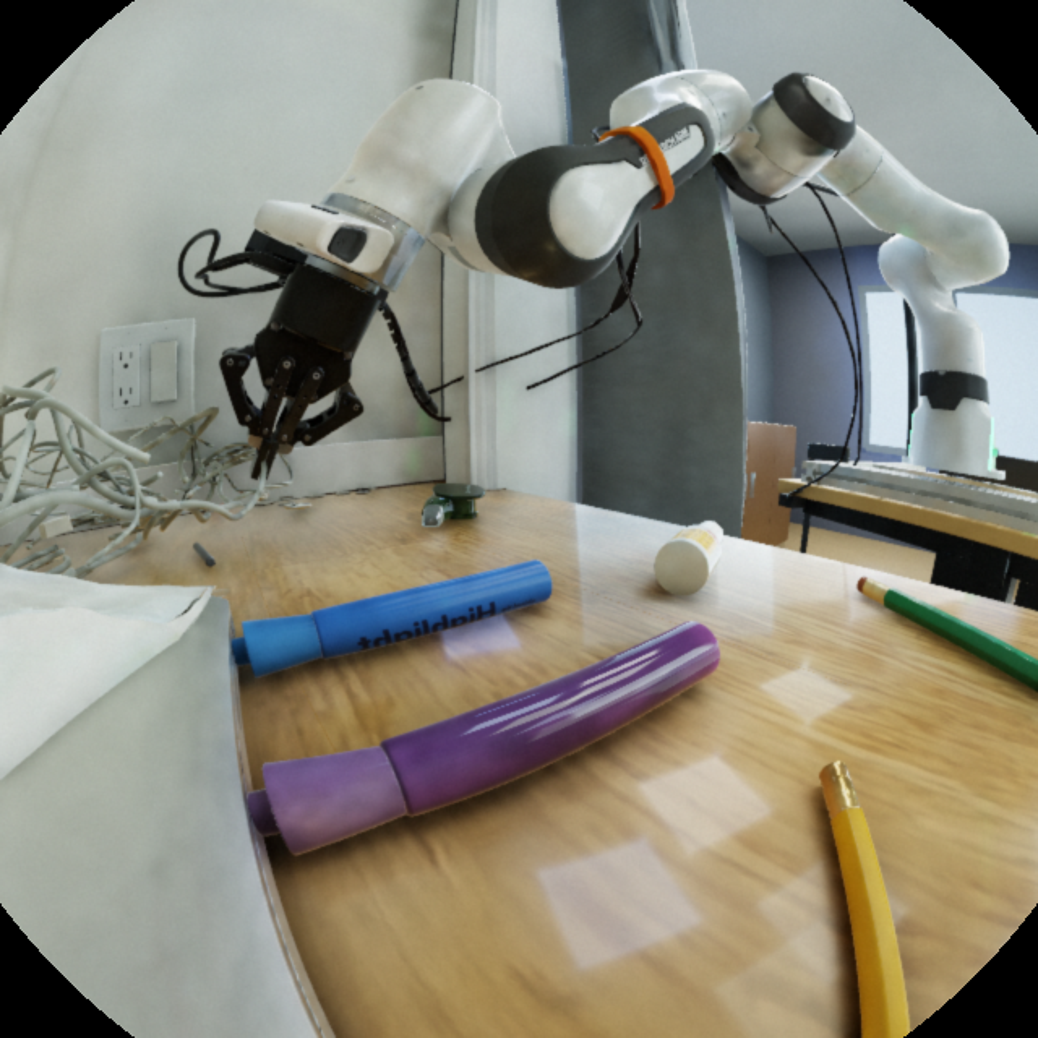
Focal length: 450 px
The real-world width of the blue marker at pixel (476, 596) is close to 1.7 cm.
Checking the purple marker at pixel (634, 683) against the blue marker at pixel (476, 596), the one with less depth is the purple marker.
